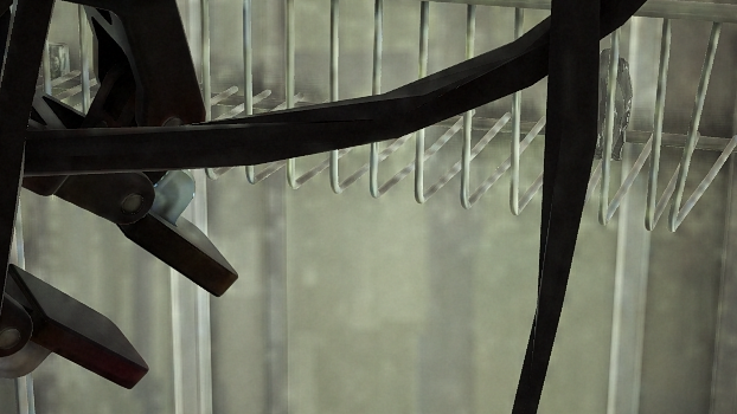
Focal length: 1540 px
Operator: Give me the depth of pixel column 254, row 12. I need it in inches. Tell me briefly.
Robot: Looks like 22.7 in.
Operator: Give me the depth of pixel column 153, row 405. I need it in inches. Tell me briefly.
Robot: Looks like 24.9 in.
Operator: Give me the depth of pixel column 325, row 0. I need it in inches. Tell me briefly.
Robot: Looks like 22.1 in.
